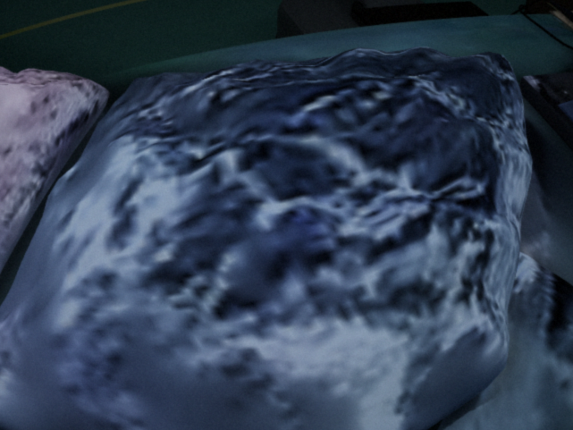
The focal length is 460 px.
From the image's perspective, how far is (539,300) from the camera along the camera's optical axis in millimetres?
261

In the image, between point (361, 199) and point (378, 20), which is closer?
point (361, 199)

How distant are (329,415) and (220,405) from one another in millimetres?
48

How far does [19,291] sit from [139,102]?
0.527 feet

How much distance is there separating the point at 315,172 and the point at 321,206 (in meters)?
0.026

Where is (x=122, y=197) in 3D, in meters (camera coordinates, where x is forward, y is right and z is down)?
(0.248, -0.092, -0.010)

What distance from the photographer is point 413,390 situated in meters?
0.203

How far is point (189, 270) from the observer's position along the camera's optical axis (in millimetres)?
222

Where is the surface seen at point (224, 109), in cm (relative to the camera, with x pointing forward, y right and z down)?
(29.5, -4.1, -6.9)

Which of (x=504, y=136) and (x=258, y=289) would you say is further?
(x=504, y=136)

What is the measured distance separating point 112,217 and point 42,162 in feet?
0.403

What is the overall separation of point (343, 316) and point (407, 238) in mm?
54

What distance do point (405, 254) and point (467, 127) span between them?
0.111 meters

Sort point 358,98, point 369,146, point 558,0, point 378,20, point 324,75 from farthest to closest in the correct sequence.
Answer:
point 378,20 > point 558,0 > point 324,75 > point 358,98 > point 369,146

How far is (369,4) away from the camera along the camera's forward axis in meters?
1.319

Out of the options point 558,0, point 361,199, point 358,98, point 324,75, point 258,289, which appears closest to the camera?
point 258,289

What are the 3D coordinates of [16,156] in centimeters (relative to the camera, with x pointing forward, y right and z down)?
(29.3, -19.6, -4.0)

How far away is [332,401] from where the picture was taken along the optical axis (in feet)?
0.622

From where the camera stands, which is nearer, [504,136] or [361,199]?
[361,199]

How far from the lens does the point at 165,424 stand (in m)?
0.194

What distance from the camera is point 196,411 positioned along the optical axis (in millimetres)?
193

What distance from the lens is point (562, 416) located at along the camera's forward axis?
211 millimetres

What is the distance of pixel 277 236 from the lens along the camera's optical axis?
224mm
